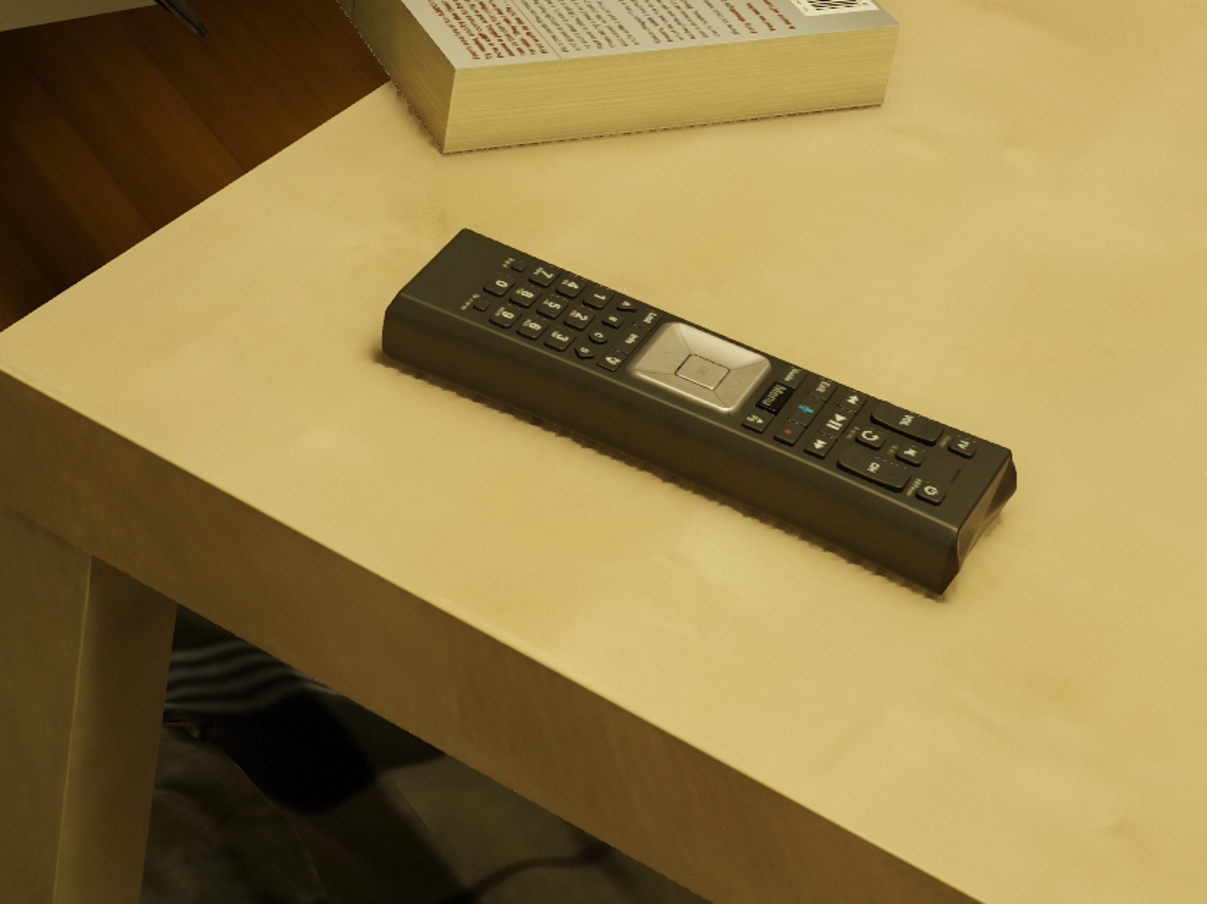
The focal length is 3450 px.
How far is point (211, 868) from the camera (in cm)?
130.7
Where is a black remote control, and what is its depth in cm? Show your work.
Position in the image: (814, 476)
Endpoints: (409, 280), (987, 527)
Apparent size = sqrt((987 - 409)^2 + (527 - 280)^2) = 629 px
Physical size ≈ 18.8 cm
Depth = focal length * physical size / apparent size = 3450 * 18.8 / 629 = 103.1 cm
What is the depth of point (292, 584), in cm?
98.5
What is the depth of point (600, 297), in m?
1.04
